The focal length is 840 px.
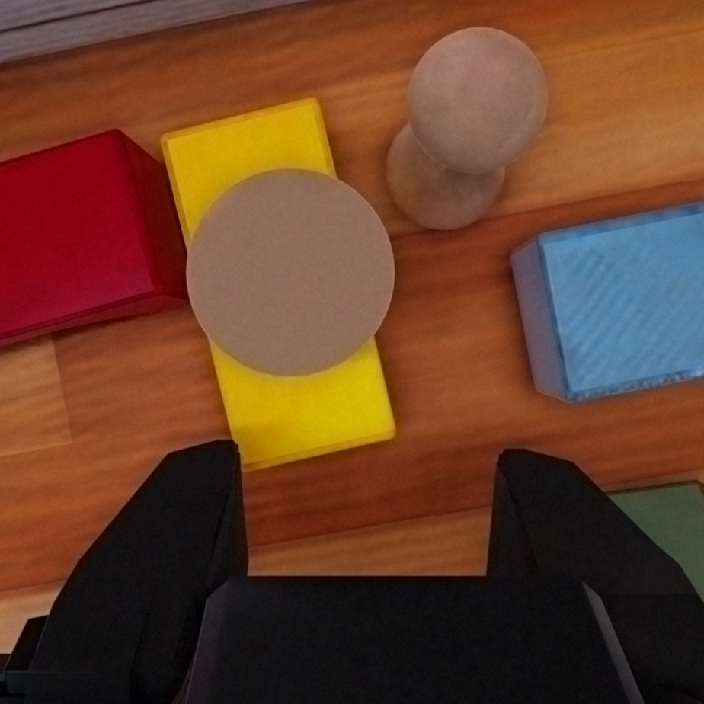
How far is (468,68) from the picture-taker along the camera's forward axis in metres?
0.114

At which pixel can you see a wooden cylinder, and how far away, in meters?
[294, 288], 0.115 meters

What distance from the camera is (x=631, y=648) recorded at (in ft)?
0.281

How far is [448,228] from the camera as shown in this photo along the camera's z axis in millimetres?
172

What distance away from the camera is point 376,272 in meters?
0.114

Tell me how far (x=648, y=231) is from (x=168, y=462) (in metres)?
0.088

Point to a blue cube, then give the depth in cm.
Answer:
(657, 274), 14.4 cm

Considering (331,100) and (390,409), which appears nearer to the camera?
(390,409)

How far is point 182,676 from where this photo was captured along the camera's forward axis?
0.283 ft

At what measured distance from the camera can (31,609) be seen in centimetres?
17.7

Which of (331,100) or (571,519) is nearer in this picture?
(571,519)

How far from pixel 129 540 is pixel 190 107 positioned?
4.10 inches

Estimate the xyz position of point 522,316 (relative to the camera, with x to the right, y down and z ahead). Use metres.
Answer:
(0.034, -0.007, 0.171)

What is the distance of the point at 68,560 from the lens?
6.95 inches

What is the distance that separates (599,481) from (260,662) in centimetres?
13.4

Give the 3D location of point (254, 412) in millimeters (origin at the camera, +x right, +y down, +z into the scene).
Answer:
(-17, 10, 146)

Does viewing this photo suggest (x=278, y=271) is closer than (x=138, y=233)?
Yes

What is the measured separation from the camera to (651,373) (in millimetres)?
144

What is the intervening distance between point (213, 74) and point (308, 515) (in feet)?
0.306
